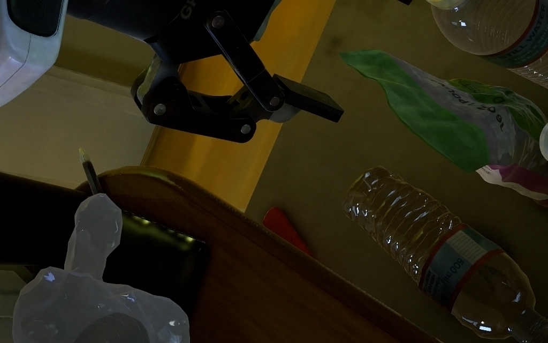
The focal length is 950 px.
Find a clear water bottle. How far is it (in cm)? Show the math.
Pixel: (448, 275)
Opposite edges: (352, 184), (546, 336)
Apparent span = √((546 - 352)² + (336 - 184)²) = 246 px
Physical span ≈ 18.7 cm
Distance from the camera = focal length × physical span / apparent span = 950 × 18.7 / 246 = 72.2 cm
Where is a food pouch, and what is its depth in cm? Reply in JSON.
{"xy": [491, 146], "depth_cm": 54.9}
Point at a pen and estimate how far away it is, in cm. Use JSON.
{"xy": [85, 164], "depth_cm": 81.0}
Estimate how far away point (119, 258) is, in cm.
75.0
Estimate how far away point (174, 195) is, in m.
0.741
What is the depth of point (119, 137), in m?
2.270
